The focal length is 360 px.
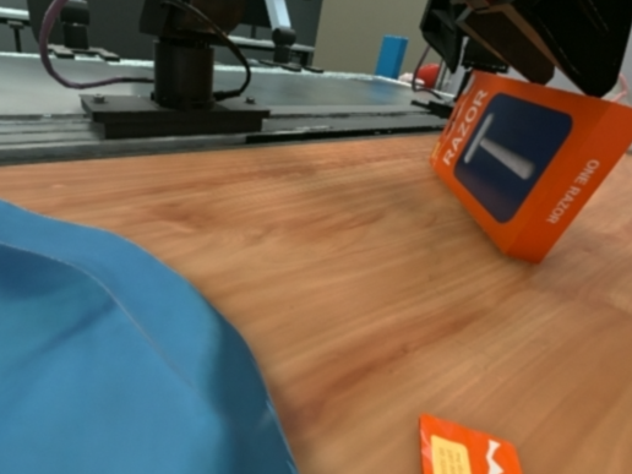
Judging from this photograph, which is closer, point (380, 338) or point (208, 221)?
point (380, 338)

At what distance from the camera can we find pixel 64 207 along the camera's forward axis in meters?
0.201

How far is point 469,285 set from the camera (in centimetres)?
21.8

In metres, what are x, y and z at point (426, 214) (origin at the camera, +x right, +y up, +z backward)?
(0.083, 0.019, -0.295)

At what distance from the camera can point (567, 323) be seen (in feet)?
0.673

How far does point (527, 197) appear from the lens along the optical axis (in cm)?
24.9

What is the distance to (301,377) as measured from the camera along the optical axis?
13.8 centimetres

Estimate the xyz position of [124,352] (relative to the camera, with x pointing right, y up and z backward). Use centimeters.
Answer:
(-5.6, -3.3, -10.0)

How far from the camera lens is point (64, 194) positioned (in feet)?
0.702

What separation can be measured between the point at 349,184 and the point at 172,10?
0.218 m

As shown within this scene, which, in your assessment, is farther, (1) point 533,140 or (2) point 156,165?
(2) point 156,165

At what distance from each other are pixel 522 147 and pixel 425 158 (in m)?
0.181

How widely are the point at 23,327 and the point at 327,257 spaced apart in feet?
0.484

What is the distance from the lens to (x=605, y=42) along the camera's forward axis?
0.708 ft

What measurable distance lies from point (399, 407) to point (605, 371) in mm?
104

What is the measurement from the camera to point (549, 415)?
0.150 meters

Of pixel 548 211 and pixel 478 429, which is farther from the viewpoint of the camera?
pixel 548 211
